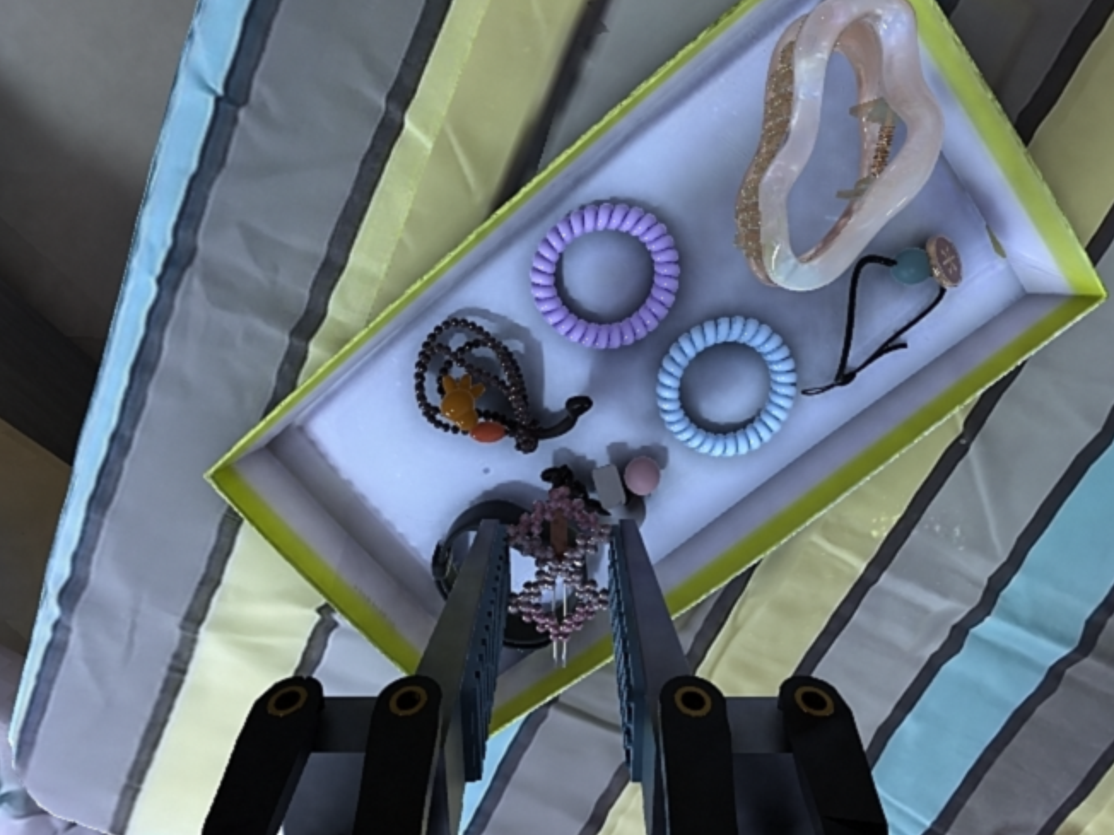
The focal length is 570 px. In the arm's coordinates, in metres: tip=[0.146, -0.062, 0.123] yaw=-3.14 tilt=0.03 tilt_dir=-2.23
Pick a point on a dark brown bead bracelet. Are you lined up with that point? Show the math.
Dark brown bead bracelet: pixel (523, 429)
Where the gripper would land: (559, 457)
Offset right in the image ≈ -0.014 m
Offset up in the image ≈ 0.017 m
Image right, in the arm's axes = (cos(yaw), sin(yaw)) = (cos(-3.14), sin(-3.14)) = (-1.000, -0.002)
Image up, in the arm's axes = (-sin(yaw), cos(yaw)) = (0.002, -1.000)
Move = offset right · image right + offset up · image up = -0.014 · (-1.000, -0.002) + 0.017 · (0.002, -1.000) = (0.014, -0.017) m
Goal = tip + move = (0.146, -0.062) + (0.014, -0.017) = (0.160, -0.079) m
Distance to move = √(0.014² + (-0.017)²) = 0.022 m
Lined up (within 0.02 m)? 0.022 ≥ 0.02, so no
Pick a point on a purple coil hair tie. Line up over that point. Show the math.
Purple coil hair tie: pixel (593, 335)
Where the gripper would land: (559, 457)
Offset right in the image ≈ 0.013 m
Offset up in the image ≈ 0.054 m
Image right, in the arm's axes = (cos(yaw), sin(yaw)) = (cos(-3.14), sin(-3.14)) = (-1.000, -0.002)
Image up, in the arm's axes = (-sin(yaw), cos(yaw)) = (0.002, -1.000)
Move = offset right · image right + offset up · image up = 0.013 · (-1.000, -0.002) + 0.054 · (0.002, -1.000) = (-0.013, -0.054) m
Goal = tip + move = (0.146, -0.062) + (-0.013, -0.054) = (0.133, -0.116) m
Distance to move = √((-0.013)² + (-0.054)²) = 0.056 m
Lined up to begin with (within 0.02 m)? 0.056 ≥ 0.02, so no
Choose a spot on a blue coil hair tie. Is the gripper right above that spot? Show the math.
Blue coil hair tie: pixel (778, 390)
Where the gripper would land: (559, 457)
Offset right in the image ≈ 0.085 m
Offset up in the image ≈ 0.032 m
Image right, in the arm's axes = (cos(yaw), sin(yaw)) = (cos(-3.14), sin(-3.14)) = (-1.000, -0.002)
Image up, in the arm's axes = (-sin(yaw), cos(yaw)) = (0.002, -1.000)
Move = offset right · image right + offset up · image up = 0.085 · (-1.000, -0.002) + 0.032 · (0.002, -1.000) = (-0.085, -0.032) m
Goal = tip + move = (0.146, -0.062) + (-0.085, -0.032) = (0.061, -0.094) m
Distance to move = √((-0.085)² + (-0.032)²) = 0.091 m
Lined up (within 0.02 m)? 0.091 ≥ 0.02, so no
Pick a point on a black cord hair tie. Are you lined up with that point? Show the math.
Black cord hair tie: pixel (909, 267)
Where the gripper would land: (559, 457)
Offset right in the image ≈ 0.127 m
Offset up in the image ≈ 0.079 m
Image right, in the arm's axes = (cos(yaw), sin(yaw)) = (cos(-3.14), sin(-3.14)) = (-1.000, -0.002)
Image up, in the arm's axes = (-sin(yaw), cos(yaw)) = (0.002, -1.000)
Move = offset right · image right + offset up · image up = 0.127 · (-1.000, -0.002) + 0.079 · (0.002, -1.000) = (-0.127, -0.079) m
Goal = tip + move = (0.146, -0.062) + (-0.127, -0.079) = (0.019, -0.141) m
Distance to move = √((-0.127)² + (-0.079)²) = 0.150 m
Lined up (within 0.02 m)? 0.150 ≥ 0.02, so no
